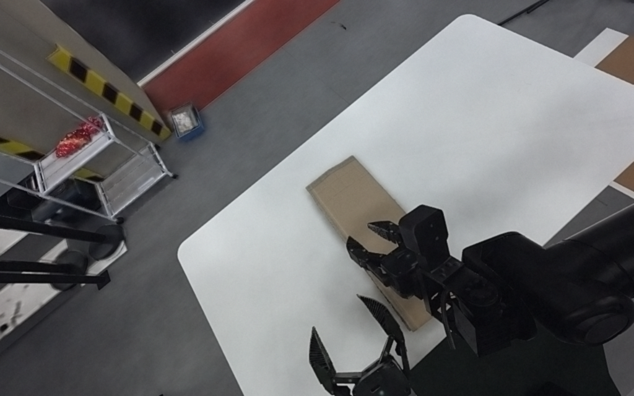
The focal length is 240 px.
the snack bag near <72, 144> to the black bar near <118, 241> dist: 71 centimetres.
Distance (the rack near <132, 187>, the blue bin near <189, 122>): 66 centimetres.
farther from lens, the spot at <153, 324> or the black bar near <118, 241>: The black bar near <118, 241>.
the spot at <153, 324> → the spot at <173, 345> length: 20 centimetres.
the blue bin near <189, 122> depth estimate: 189 centimetres.
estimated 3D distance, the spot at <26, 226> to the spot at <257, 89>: 171 centimetres.
